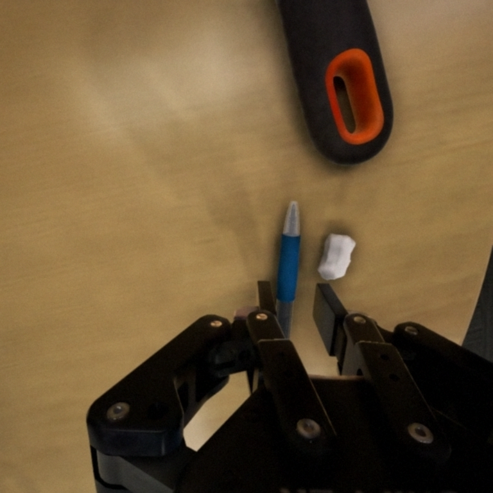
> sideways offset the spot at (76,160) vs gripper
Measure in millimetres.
left 115
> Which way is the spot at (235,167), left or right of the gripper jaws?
left
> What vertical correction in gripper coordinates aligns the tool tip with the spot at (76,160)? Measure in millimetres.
up 74
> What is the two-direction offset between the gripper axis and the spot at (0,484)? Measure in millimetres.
left 211, down 162
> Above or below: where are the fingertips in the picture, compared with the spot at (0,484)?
above
